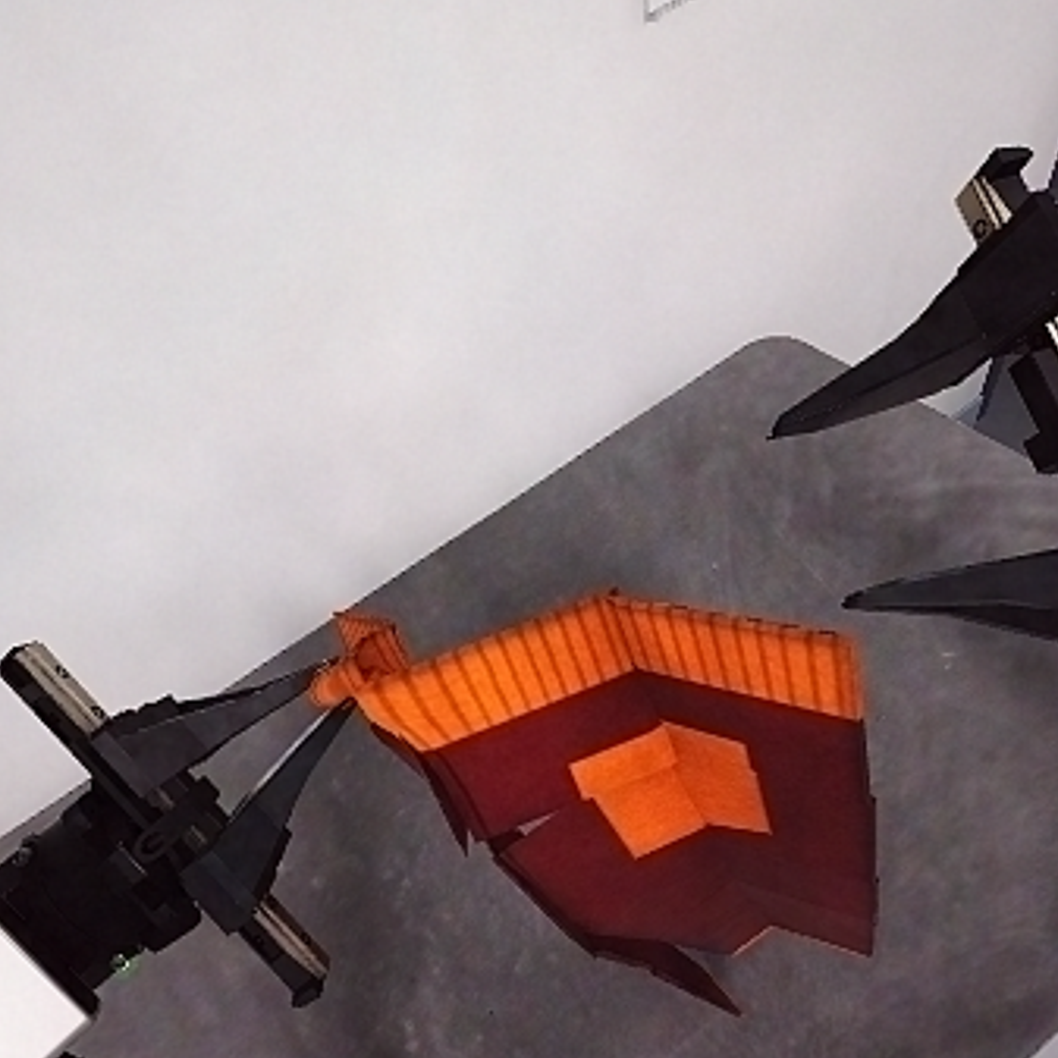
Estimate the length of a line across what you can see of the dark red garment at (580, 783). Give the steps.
Real size ~ 23.3 cm
Endpoints: (386, 745), (875, 842)
Apparent size = sqrt((875 - 386)**2 + (842 - 745)**2) = 499 px
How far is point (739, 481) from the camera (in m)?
0.919
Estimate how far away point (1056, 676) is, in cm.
67.7
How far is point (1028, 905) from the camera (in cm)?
57.7
